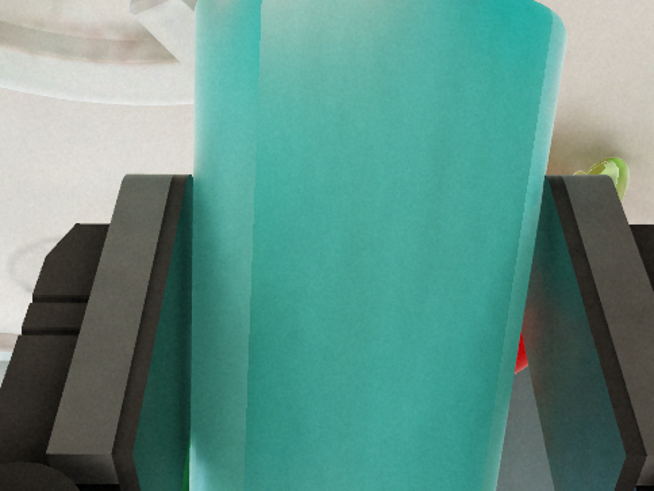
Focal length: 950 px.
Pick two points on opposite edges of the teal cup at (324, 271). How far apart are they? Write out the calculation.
Physical span ≈ 3.4 cm
Edge pixels: (191, 270), (529, 275)
Span in pixels = √((529 − 191)² + (275 − 270)²) = 338 px
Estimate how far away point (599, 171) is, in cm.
18.7
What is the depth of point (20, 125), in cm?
19.7
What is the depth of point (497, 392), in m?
0.095
